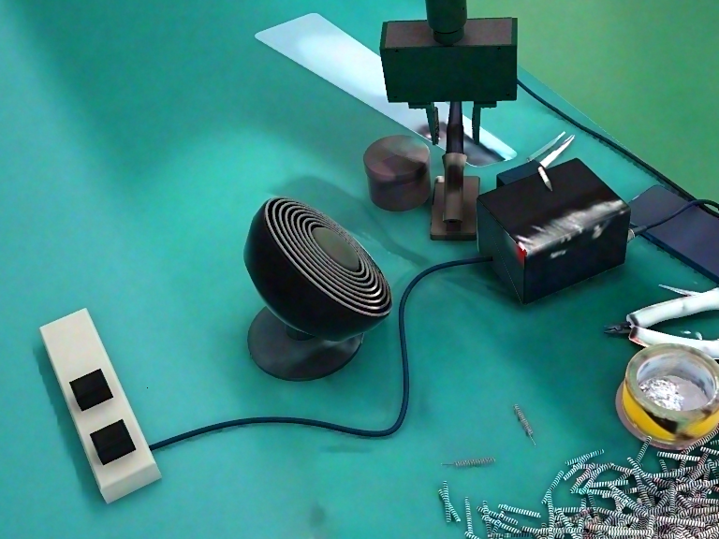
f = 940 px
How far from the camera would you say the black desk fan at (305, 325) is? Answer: 39.0 in
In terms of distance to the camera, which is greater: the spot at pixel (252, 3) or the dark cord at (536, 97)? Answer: the spot at pixel (252, 3)
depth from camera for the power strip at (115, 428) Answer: 37.9 in
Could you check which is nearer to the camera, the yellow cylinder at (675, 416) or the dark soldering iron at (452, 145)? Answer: the yellow cylinder
